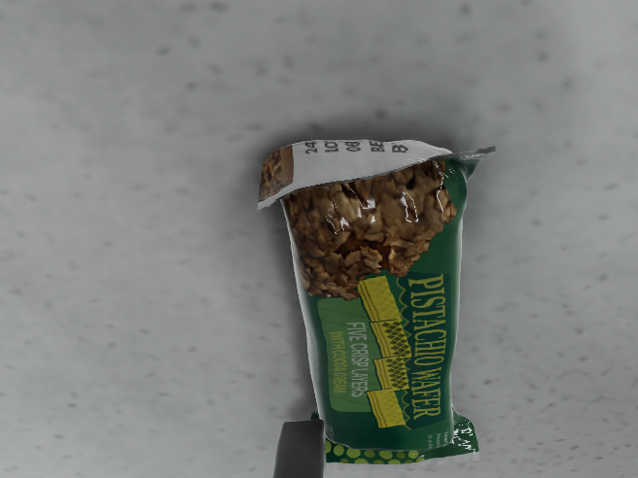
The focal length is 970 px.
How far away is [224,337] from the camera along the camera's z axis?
0.284 m

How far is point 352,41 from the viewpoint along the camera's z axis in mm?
209

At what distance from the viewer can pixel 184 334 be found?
283mm

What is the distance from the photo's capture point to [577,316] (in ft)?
0.920

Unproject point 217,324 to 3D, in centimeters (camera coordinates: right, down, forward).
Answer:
(-2.9, 2.5, 28.0)

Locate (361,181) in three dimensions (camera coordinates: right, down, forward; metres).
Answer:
(0.010, -0.013, 0.221)

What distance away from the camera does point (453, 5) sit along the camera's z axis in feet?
0.667

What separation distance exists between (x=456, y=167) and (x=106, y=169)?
3.31 inches

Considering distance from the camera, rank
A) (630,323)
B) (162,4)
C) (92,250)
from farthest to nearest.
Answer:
(630,323), (92,250), (162,4)

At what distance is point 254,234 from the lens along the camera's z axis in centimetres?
25.3

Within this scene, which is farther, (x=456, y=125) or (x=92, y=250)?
(x=92, y=250)

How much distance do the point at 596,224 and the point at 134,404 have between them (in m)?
0.154

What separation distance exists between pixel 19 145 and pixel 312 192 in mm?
70

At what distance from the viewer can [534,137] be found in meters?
0.230

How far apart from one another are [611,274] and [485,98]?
7.5cm

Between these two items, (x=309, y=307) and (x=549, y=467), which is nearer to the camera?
(x=309, y=307)

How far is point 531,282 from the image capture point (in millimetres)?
269
